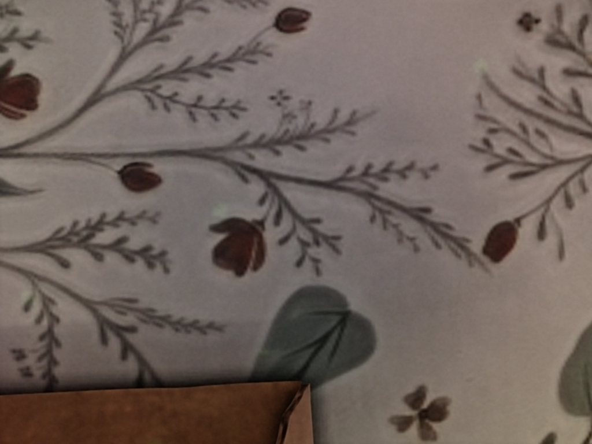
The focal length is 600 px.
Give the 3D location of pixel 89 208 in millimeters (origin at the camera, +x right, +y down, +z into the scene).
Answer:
(-42, -3, 122)

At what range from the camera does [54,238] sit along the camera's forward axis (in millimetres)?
122

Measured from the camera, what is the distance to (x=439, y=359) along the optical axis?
0.394ft

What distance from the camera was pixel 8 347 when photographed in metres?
0.121

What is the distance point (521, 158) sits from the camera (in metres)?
0.121

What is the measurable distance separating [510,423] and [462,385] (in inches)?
0.47

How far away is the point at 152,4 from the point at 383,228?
66 millimetres

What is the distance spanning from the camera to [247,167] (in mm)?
122

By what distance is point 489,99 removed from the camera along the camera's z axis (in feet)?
0.399

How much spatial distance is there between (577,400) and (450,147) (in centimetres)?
5.6

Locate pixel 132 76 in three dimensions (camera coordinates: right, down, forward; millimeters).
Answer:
(-33, -30, 123)

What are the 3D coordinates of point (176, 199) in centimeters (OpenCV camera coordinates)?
(-2.4, -0.5, 12.2)

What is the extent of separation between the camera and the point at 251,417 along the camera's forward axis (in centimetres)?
10.7

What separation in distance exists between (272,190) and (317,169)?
1.0cm

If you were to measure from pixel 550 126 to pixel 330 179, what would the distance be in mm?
46

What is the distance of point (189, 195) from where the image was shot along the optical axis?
0.400 ft

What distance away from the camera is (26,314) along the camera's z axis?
0.121 meters

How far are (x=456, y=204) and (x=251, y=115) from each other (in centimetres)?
4.5
